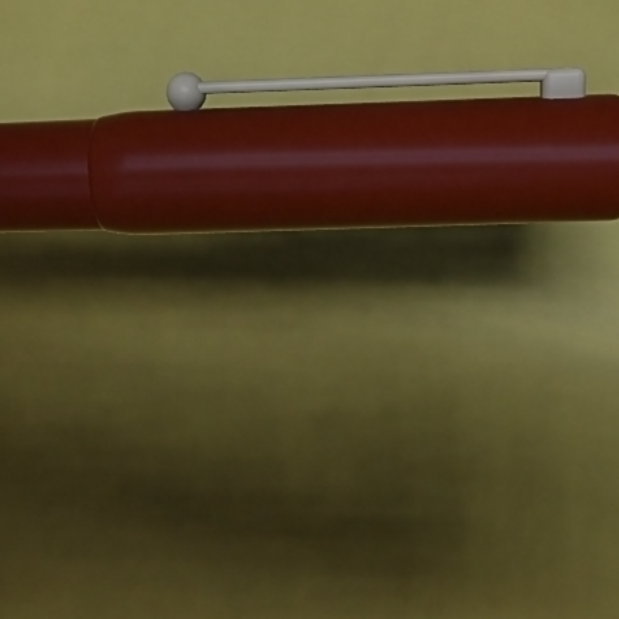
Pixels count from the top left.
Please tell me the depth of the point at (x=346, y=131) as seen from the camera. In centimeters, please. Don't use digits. fourteen centimetres
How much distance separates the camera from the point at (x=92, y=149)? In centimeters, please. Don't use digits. fourteen centimetres
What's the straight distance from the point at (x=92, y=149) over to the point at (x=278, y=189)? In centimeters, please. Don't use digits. two centimetres
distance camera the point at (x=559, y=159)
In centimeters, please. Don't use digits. thirteen centimetres
